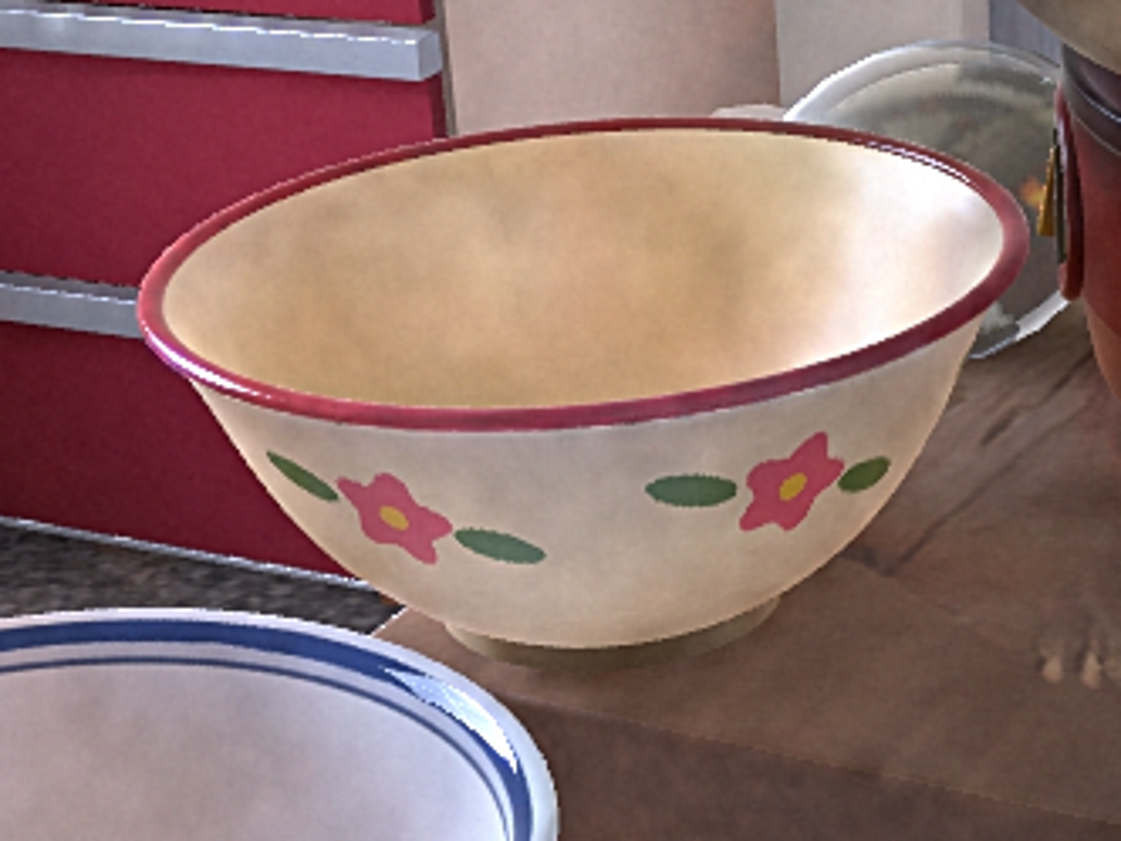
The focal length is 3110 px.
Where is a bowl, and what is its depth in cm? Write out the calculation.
Pixel: (704, 396)
Opposite edges: (213, 414), (958, 377)
Apparent size = sqrt((958 - 213)**2 + (414 - 377)**2) = 746 px
True size ~ 14.7 cm
Depth = focal length * true size / apparent size = 3110 * 14.7 / 746 = 61.3 cm
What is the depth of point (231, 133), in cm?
243.8
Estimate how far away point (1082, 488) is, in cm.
71.2
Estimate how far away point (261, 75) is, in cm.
240.0
